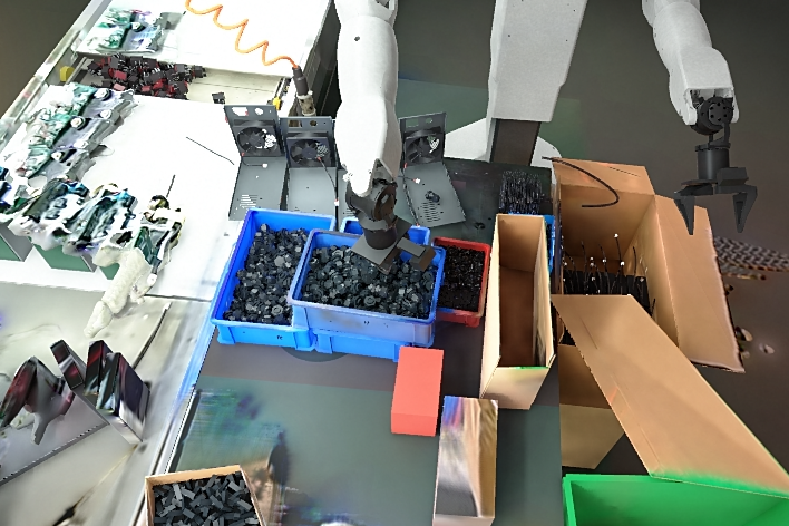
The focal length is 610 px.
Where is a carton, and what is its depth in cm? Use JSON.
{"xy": [471, 453], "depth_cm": 103.8}
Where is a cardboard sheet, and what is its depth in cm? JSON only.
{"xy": [693, 427], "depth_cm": 117.8}
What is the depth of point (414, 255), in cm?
107.3
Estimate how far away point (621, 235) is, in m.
1.730
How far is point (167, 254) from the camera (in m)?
1.323
